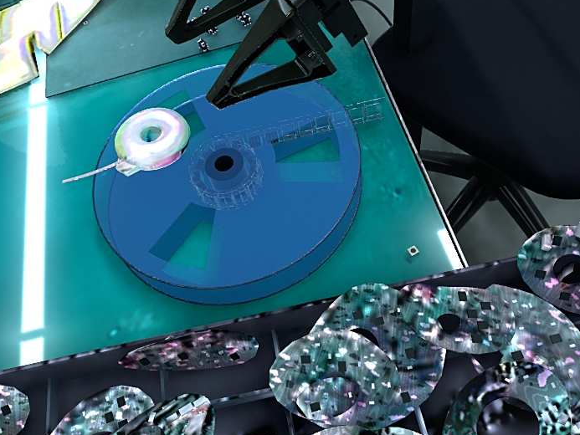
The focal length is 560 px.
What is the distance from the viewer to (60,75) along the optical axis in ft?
1.531

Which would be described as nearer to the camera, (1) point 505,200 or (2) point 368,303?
(2) point 368,303

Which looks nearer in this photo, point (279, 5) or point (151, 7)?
point (279, 5)

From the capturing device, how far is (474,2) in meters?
0.939

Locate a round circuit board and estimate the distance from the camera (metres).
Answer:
(556, 403), 0.265 metres

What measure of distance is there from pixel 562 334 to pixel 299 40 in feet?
0.689

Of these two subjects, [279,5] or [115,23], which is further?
[115,23]

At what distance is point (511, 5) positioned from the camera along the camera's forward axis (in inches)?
36.33

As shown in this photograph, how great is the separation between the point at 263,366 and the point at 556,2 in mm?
858

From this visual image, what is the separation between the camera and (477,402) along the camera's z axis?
11.10 inches

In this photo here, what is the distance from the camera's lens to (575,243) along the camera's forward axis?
298 millimetres

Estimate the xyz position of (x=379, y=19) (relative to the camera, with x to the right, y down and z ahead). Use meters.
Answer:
(0.260, -0.576, 1.636)

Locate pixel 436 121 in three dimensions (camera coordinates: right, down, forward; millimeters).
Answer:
(221, -145, 854)

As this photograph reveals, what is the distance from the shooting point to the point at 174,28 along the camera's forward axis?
373 millimetres

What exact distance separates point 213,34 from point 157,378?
0.283 meters

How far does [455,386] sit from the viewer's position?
0.993 feet

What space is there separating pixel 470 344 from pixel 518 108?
2.041 ft

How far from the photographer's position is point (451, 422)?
283 mm
